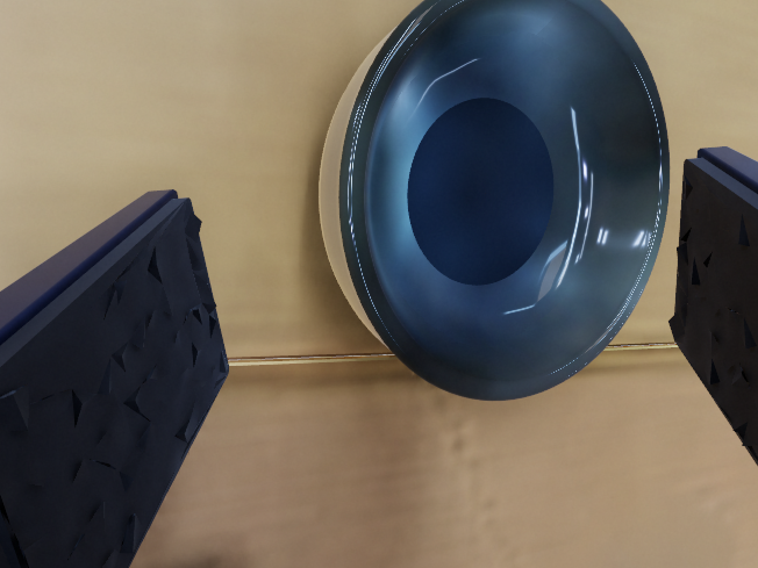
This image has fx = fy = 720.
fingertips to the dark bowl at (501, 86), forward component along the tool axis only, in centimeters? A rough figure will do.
The dark bowl at (501, 86): 9 cm.
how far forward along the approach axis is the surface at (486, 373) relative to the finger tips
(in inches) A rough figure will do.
2 in in the pointing direction.
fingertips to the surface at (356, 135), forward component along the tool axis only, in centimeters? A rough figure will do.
Approx. 4 cm.
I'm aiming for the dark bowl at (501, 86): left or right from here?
The dark bowl at (501, 86)? right.
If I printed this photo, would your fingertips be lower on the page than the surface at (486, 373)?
No.
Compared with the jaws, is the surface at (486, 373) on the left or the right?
Right for the surface at (486, 373).
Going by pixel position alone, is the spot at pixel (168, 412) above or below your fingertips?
In the picture, the spot at pixel (168, 412) is below the fingertips.
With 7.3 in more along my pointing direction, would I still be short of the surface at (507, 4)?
no
